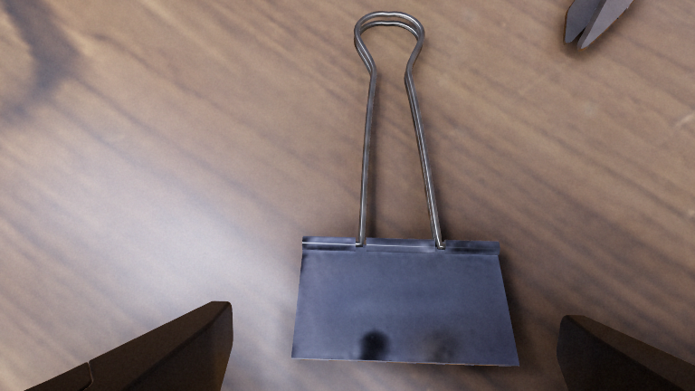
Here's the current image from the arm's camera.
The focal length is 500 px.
Range to the scissors at x=587, y=11? 146 mm
Which is farther away in this picture, the point at x=449, y=67 or the binder clip at x=430, y=322? the point at x=449, y=67
Depth-wise, how much farther is the point at x=18, y=19 than the point at x=675, y=345? 23 mm
Estimate depth: the point at x=324, y=262. 127 mm
Please determine how far apart the scissors at x=587, y=11 and the binder clip at x=430, y=322 are. 102 mm
